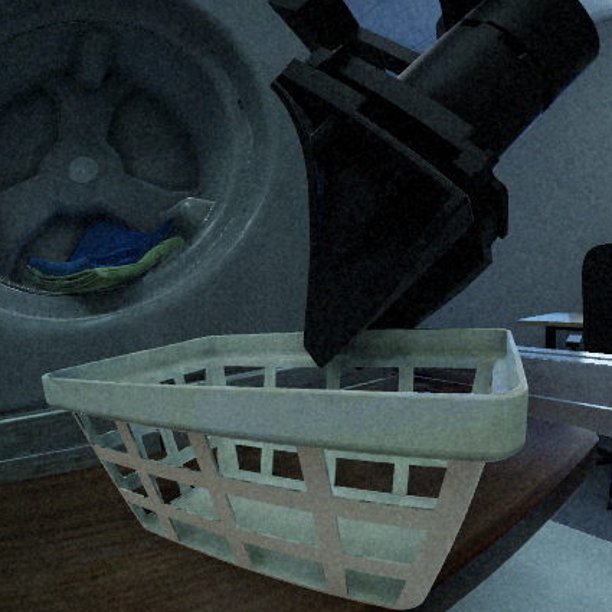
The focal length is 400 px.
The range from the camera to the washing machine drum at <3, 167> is 27.0 centimeters.
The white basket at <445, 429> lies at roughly 5.8 centimeters from the camera.
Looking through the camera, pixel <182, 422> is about 8.4 centimeters away.
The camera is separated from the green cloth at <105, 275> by 21.4 centimeters.
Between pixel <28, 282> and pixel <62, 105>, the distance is 16.8 centimeters.
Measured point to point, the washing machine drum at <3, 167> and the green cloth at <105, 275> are 19.4 centimeters apart.
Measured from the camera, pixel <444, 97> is 13.6 centimeters away.
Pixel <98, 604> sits 8.0 centimeters from the camera.
